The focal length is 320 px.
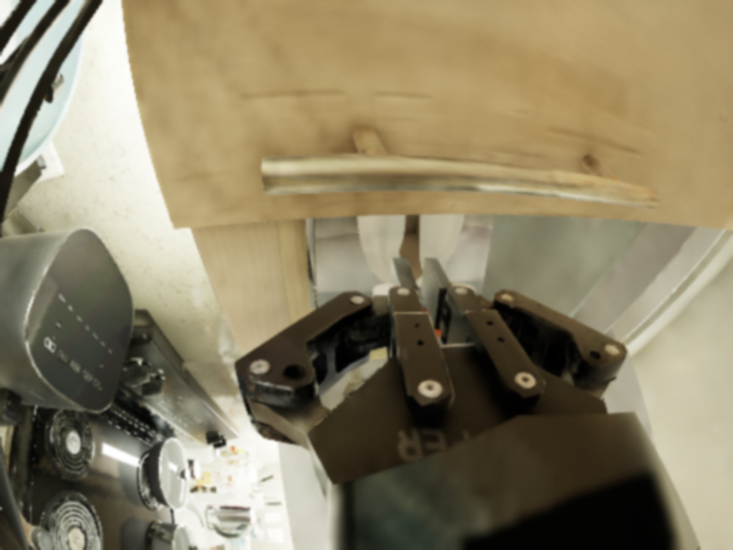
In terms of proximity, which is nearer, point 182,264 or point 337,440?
point 337,440

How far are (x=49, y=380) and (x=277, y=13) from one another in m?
0.48

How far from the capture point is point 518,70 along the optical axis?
104 mm

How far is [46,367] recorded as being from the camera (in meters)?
0.26

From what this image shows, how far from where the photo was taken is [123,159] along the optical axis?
1.170ft

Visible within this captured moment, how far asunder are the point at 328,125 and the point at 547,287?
0.41m

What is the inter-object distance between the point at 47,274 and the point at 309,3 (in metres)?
0.46

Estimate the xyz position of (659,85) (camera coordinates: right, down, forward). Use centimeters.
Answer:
(16.5, -10.7, 10.6)

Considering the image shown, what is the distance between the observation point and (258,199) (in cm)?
13.3

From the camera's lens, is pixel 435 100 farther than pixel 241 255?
No

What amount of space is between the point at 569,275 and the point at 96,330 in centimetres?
70.6

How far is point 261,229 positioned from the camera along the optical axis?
0.17 metres

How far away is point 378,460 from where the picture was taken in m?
0.06

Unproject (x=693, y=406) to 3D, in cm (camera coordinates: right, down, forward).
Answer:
(85.9, 34.4, 48.6)

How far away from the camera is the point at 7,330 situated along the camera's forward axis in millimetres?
219

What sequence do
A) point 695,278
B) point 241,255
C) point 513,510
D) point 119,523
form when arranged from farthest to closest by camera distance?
point 119,523, point 695,278, point 241,255, point 513,510

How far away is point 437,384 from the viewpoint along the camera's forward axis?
0.07m
